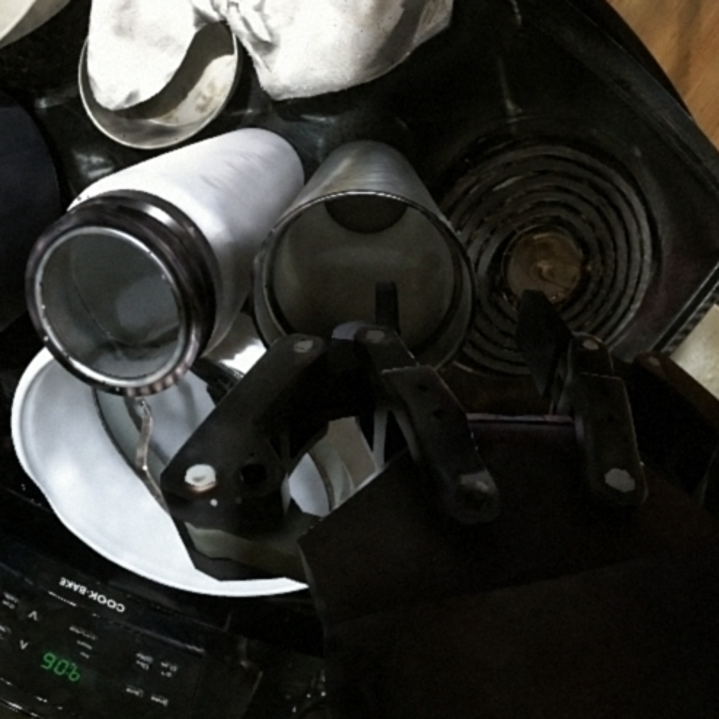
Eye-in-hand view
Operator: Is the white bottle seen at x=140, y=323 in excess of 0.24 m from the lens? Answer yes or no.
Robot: no
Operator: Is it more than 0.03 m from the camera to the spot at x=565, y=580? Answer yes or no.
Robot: yes
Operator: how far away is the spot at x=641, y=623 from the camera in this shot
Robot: 0.034 m
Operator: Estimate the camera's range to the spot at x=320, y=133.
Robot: 0.300 m
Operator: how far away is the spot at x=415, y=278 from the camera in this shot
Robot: 0.233 m
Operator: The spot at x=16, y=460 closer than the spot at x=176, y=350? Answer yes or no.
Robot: no
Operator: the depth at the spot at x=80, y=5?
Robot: 0.228 m
